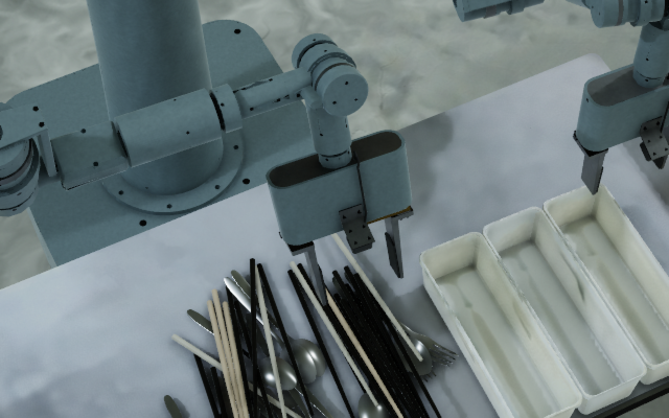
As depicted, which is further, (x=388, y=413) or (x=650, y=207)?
(x=650, y=207)

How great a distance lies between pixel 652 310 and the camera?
1.855 meters

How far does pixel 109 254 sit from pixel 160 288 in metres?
0.088

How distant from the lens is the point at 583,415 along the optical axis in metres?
1.777

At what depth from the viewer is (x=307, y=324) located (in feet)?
6.071

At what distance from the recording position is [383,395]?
1.773 metres

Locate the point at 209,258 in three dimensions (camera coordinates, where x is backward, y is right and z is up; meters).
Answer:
(-1.907, -0.163, -0.065)

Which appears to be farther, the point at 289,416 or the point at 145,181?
the point at 145,181

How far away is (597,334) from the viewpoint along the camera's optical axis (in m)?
1.824

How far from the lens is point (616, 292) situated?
1.870 meters

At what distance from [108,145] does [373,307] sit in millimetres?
518

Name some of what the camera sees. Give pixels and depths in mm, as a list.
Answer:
- spoon (305,371): 1799 mm
- black chopstick (255,325): 1822 mm
- white tray (516,365): 1813 mm
- light chopstick (214,364): 1802 mm

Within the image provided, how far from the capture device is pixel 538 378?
180.2 centimetres

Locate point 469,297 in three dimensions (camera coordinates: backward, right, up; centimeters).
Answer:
(-186.9, 17.3, -11.3)

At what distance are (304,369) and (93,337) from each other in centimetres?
27.3

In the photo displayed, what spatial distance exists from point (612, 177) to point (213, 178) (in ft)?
2.458

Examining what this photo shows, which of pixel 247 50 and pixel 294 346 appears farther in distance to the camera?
pixel 247 50

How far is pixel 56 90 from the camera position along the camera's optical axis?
257.2 centimetres
